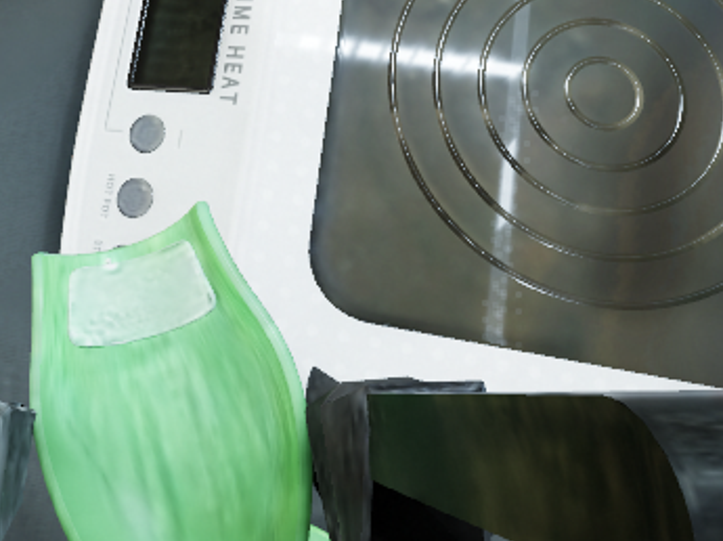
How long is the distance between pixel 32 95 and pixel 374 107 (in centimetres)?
8.8

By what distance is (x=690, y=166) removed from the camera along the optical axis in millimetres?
196

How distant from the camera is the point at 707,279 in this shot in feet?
0.63

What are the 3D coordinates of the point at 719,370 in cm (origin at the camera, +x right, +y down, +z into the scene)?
(6.7, 1.8, 19.0)

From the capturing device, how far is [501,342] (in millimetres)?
183

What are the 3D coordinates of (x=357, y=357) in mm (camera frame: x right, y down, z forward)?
(-2, 17, 177)

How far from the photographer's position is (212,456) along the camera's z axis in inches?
4.54

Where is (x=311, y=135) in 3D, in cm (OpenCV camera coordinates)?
(-1.1, -2.8, 18.2)

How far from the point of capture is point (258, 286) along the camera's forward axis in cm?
17.5

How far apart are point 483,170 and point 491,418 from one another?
12.9 centimetres

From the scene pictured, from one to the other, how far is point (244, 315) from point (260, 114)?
0.08 m

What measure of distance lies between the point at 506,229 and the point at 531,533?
131 mm

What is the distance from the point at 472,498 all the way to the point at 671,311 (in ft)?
0.44

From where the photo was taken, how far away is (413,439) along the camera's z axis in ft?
0.26

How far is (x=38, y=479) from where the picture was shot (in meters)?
0.19

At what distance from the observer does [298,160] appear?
0.18 m

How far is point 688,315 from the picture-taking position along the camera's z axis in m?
0.19
